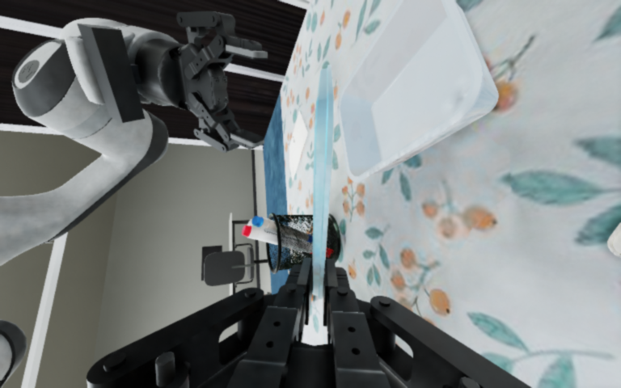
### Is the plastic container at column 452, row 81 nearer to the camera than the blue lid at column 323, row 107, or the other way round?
The blue lid

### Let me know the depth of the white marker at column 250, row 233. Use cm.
29.1 cm

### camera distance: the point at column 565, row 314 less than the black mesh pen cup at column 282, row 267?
Yes

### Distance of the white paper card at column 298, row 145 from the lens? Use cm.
52.3 cm

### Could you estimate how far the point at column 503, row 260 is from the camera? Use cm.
14.6 cm

